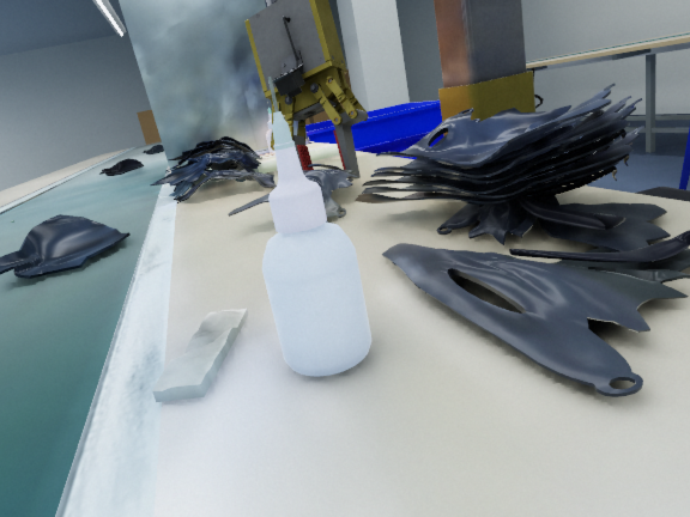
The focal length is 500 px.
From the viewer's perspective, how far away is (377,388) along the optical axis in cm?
19.4

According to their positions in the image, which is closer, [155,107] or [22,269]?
[22,269]

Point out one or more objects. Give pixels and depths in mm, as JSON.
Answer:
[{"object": "white squeeze bottle", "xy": [324, 274], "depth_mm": 192}, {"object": "pale flat block", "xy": [198, 377], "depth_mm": 211}, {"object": "dark jagged sheet", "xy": [72, 248], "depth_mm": 546}, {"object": "dark jagged sheets", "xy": [474, 152], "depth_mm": 355}]

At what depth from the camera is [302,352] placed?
203 millimetres

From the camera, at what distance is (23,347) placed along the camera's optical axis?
0.309m

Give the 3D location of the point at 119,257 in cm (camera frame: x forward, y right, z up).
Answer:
(49.4, -22.9, 0.1)

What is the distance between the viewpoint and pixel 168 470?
168 mm

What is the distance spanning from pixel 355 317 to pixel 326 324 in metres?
0.014

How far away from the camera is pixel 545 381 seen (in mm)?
182

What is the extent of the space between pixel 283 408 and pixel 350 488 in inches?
2.03

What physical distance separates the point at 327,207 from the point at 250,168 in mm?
391

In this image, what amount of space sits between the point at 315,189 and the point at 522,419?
10.9cm

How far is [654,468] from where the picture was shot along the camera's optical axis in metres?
0.139

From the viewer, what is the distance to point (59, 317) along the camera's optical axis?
0.352m

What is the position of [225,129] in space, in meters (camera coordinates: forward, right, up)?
(1.139, -0.275, 0.296)

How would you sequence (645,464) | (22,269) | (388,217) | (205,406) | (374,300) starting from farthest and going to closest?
(22,269)
(388,217)
(374,300)
(205,406)
(645,464)

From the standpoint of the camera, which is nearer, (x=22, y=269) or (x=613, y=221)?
(x=613, y=221)

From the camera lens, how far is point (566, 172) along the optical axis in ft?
1.012
